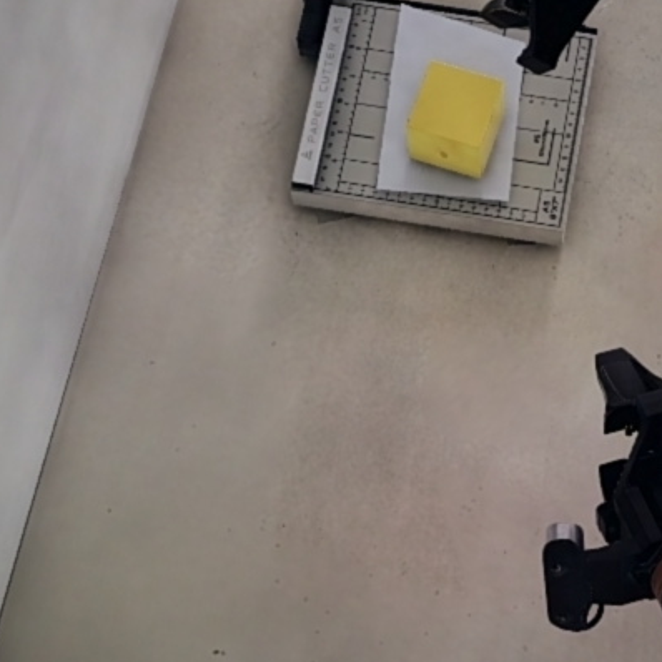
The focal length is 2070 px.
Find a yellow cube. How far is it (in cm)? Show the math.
Position in the image: (459, 125)
Endpoints: (439, 166), (471, 71)
Apparent size = sqrt((471 - 439)^2 + (166 - 71)^2) = 100 px
Real size ≈ 8.2 cm
Depth = focal length * real size / apparent size = 2070 * 8.2 / 100 = 169.7 cm
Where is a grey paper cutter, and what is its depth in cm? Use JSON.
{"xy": [341, 17], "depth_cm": 169.0}
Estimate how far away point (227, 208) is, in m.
1.68
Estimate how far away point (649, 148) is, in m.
1.70
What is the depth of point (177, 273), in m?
1.66
